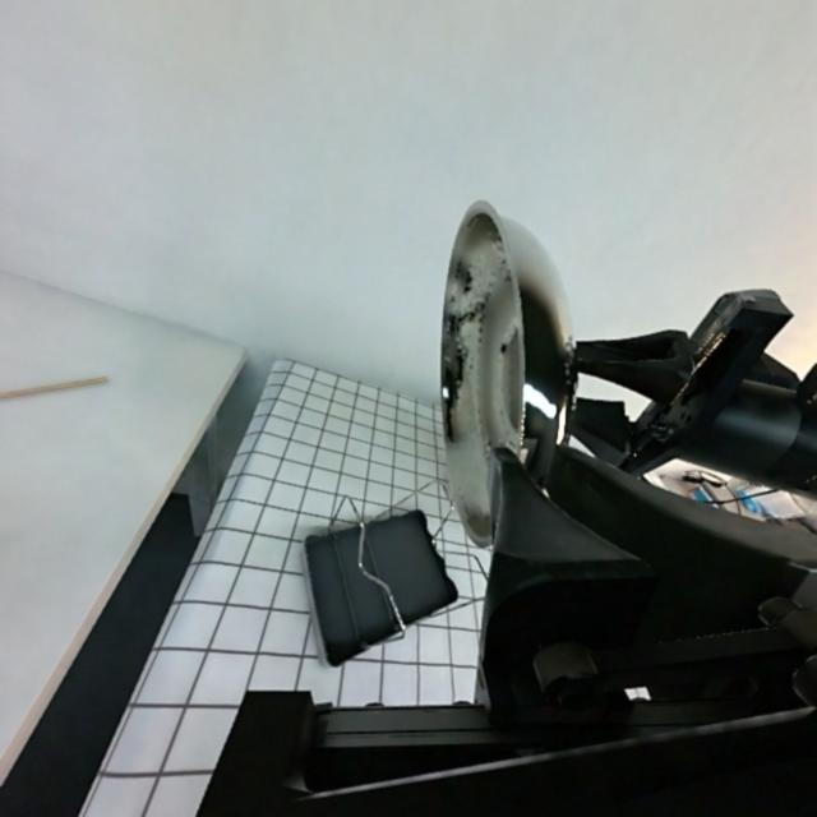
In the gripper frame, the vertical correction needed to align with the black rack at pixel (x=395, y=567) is 310 millimetres down.
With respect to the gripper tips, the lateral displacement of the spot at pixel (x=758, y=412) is 138 millimetres right.
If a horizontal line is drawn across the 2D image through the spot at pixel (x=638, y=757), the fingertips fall above it.
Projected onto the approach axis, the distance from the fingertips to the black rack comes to 206 millimetres.
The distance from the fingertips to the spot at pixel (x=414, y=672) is 384 millimetres.
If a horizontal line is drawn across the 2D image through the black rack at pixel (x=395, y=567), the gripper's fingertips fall above it.
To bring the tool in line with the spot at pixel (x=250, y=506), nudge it left.
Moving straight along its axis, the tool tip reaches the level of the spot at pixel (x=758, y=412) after 42 millimetres.
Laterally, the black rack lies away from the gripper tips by 65 millimetres left.
